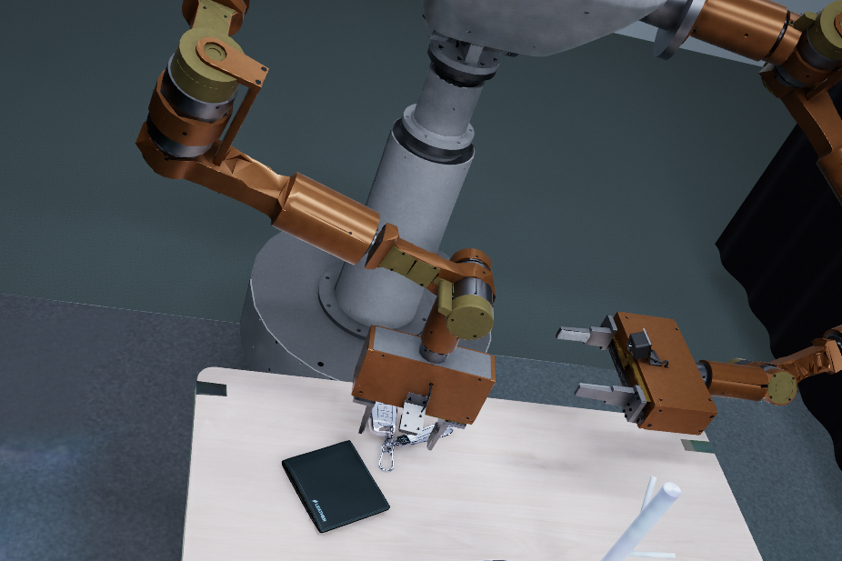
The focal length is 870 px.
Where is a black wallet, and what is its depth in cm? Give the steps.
Pixel: (320, 487)
Edge pixels: (301, 503), (367, 468)
Span in the image = sqrt((367 - 301)^2 + (503 - 468)^2) = 75 px
Real span: about 10.0 cm
Depth = focal length * real span / span in the image = 870 * 10.0 / 75 = 116.0 cm
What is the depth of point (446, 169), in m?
1.555
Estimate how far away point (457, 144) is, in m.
1.545
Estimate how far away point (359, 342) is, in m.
1.772
